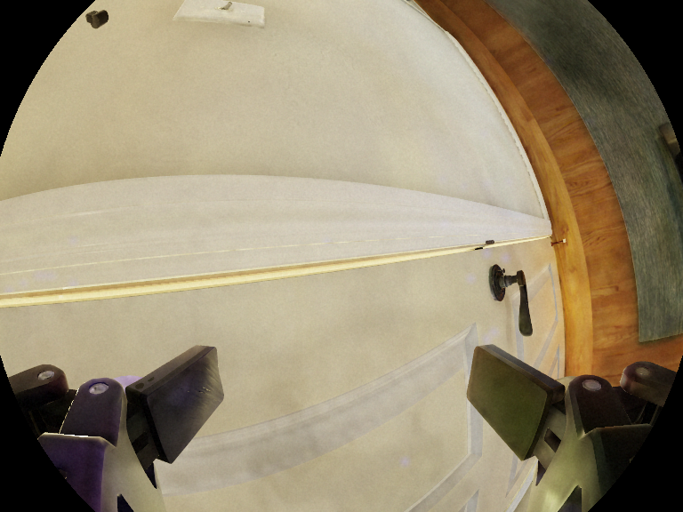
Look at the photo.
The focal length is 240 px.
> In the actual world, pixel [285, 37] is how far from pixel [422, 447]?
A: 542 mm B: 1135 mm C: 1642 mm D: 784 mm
A: 542 mm
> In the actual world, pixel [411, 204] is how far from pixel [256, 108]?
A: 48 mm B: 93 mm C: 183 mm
C: 183 mm
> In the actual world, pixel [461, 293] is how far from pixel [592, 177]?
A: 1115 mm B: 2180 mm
A: 1115 mm
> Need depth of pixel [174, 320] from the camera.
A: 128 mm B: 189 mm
A: 128 mm
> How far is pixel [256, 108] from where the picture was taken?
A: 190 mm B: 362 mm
A: 190 mm
